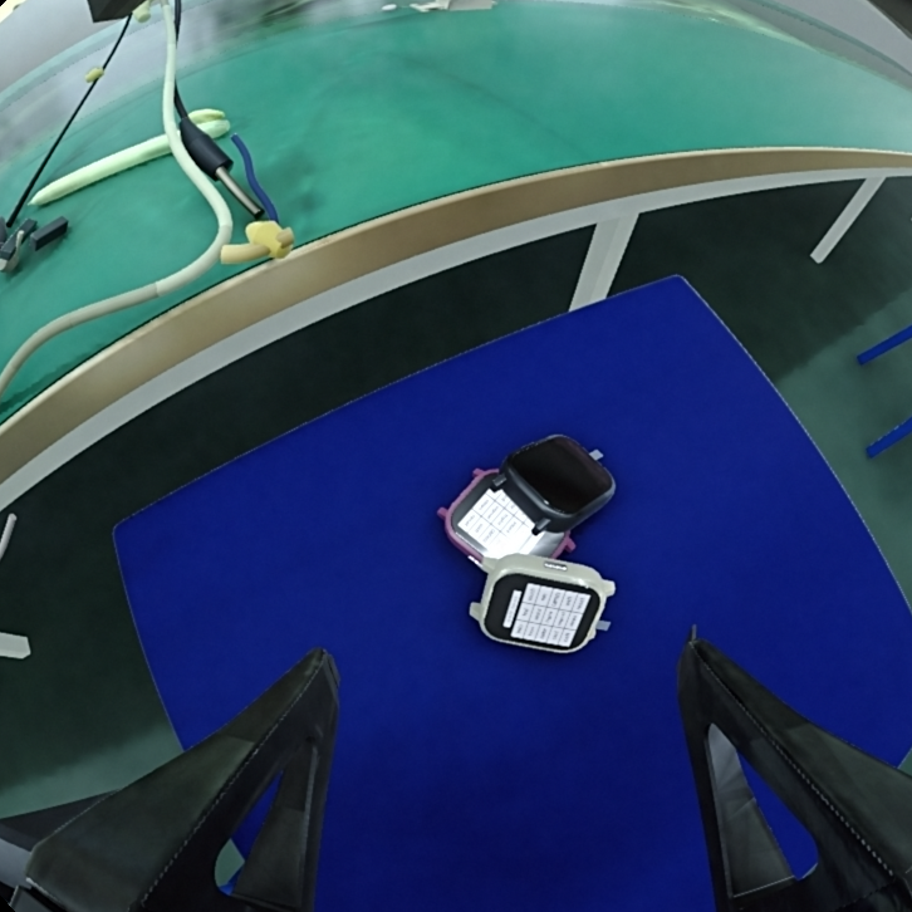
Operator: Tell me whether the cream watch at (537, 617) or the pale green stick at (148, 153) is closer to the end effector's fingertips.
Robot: The cream watch is nearer.
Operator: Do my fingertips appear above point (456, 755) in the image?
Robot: Yes.
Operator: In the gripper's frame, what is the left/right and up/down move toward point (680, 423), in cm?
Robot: The alignment correction needed for point (680, 423) in the gripper's own frame is 9.6 cm right and 1.1 cm down.
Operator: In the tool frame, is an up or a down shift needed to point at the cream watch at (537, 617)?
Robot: It's down.
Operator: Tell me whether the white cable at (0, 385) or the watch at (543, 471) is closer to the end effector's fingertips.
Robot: The watch is nearer.
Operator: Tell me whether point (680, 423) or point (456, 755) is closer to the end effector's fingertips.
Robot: Point (456, 755) is nearer.
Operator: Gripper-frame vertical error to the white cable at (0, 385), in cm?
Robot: Move 6.4 cm up.
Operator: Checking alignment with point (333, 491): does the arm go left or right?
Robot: Looks like left.
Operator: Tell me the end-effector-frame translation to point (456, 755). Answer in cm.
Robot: Go 2.4 cm left, 10.8 cm down and 3.4 cm forward.
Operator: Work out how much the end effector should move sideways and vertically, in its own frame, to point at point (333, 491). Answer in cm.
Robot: The in-plane displacement from the gripper axis to point (333, 491) amounts to 8.3 cm left and 2.5 cm down.
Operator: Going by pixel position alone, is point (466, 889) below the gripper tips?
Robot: Yes.
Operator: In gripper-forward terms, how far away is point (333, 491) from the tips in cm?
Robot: Point (333, 491) is 12.1 cm ahead.
